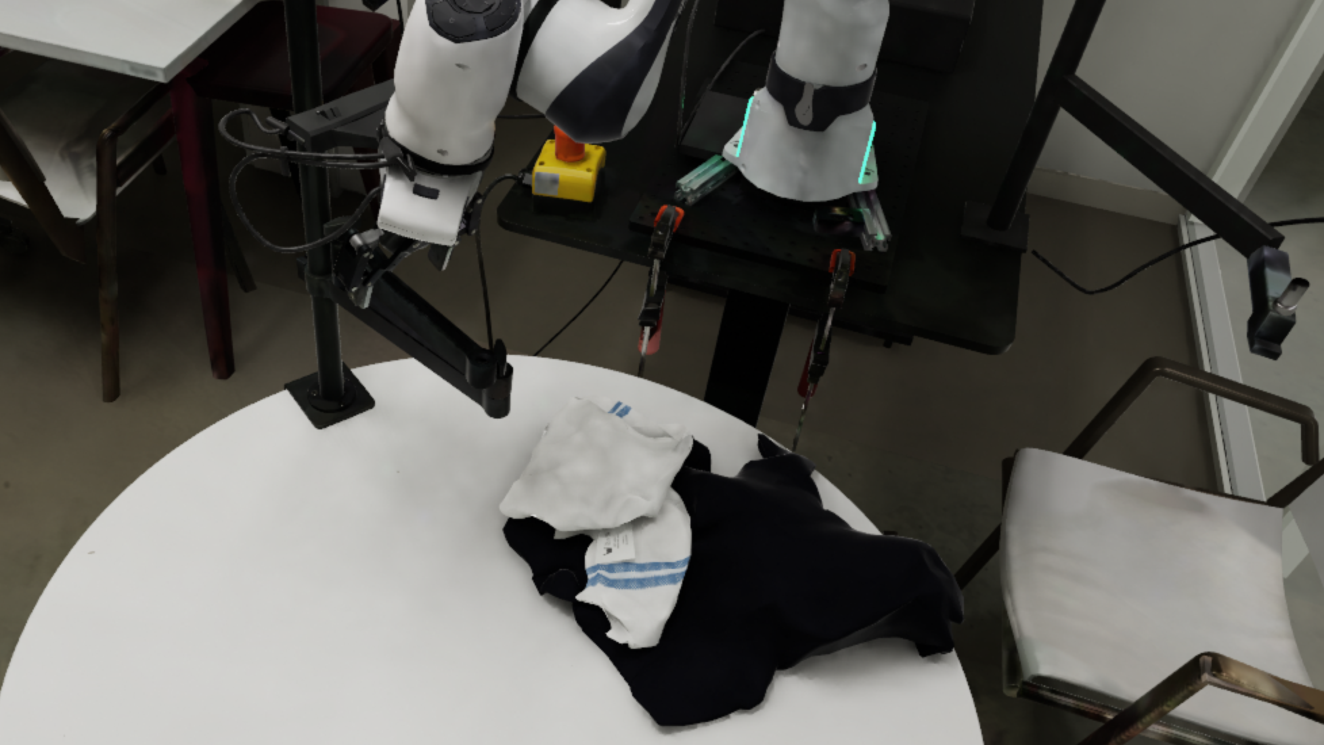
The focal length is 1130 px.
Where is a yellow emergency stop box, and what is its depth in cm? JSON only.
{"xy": [584, 198], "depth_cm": 132.7}
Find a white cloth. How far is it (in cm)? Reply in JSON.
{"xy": [612, 482], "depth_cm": 113.5}
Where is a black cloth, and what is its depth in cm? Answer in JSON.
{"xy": [785, 611], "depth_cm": 104.4}
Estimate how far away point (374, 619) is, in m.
1.094
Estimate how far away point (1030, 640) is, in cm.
146.0
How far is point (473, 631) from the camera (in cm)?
109.0
